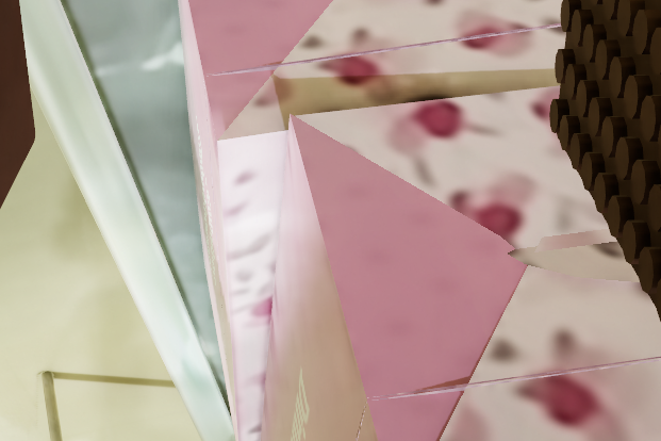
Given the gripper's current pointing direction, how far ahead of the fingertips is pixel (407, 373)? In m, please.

approx. 0.026 metres

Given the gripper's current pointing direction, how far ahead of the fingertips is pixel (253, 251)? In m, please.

approx. 0.088 metres

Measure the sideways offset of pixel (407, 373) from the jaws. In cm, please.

right 1.8 centimetres

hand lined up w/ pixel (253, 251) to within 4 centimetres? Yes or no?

no

